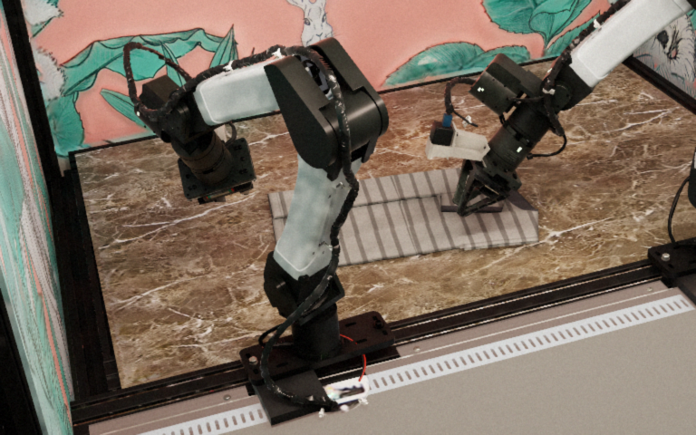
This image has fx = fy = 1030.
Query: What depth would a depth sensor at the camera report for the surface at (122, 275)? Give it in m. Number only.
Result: 1.58
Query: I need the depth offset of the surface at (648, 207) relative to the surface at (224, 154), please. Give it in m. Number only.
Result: 0.26
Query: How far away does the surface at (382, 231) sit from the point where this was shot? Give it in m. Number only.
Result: 1.63
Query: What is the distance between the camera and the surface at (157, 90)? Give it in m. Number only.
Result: 1.35
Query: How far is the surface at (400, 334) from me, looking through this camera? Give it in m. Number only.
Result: 1.41
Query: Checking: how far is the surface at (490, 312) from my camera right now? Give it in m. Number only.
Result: 1.44
